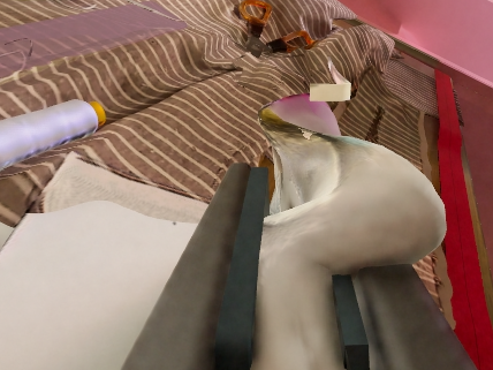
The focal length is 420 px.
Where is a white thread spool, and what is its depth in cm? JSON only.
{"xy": [59, 121], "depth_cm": 19.5}
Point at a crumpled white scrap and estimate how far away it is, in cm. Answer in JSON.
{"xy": [346, 181], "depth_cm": 4.5}
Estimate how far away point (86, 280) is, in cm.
15.7
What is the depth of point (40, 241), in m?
0.162
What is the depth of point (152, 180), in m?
0.207
